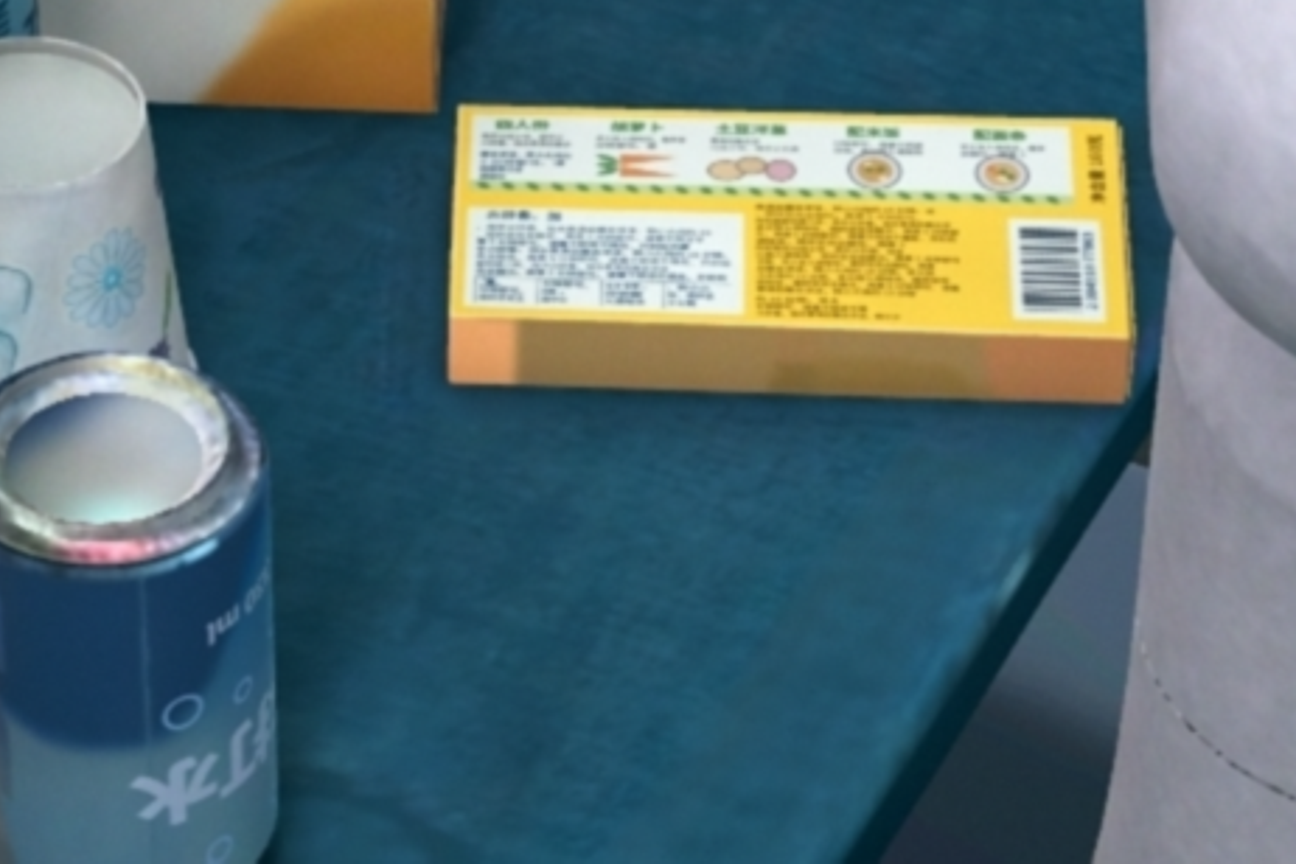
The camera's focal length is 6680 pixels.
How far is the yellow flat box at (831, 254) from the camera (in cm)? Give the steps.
Physical size ~ 15.3 cm
Opposite edges: (451, 246), (1130, 261)
Apparent size = sqrt((1130 - 451)**2 + (261 - 246)**2) = 679 px
Depth = focal length * physical size / apparent size = 6680 * 15.3 / 679 = 150.5 cm
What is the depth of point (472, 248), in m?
1.506
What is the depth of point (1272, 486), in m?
1.151
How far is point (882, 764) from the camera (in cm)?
141.9
